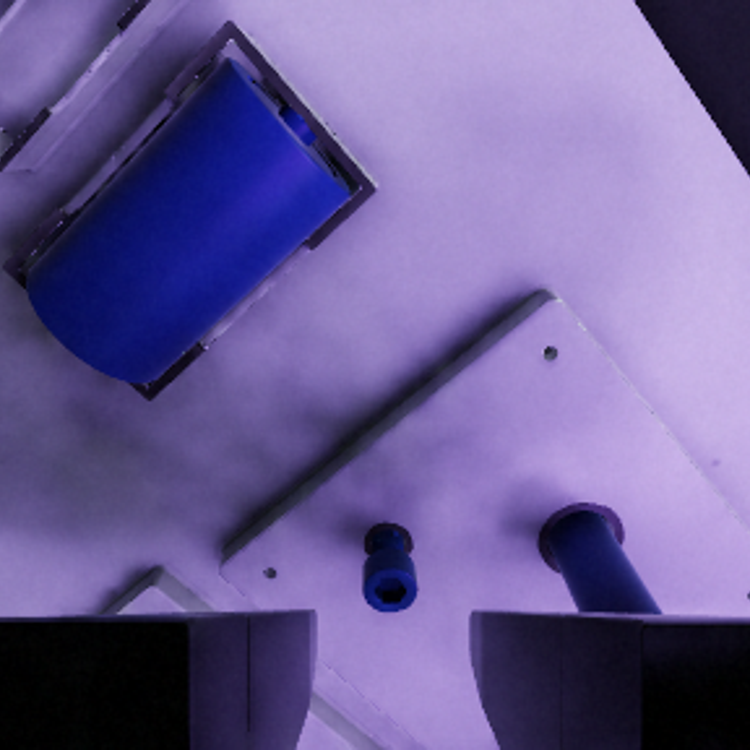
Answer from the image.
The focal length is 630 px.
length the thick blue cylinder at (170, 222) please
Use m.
0.061 m
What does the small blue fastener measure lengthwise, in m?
0.020 m
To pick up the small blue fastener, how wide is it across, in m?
0.013 m
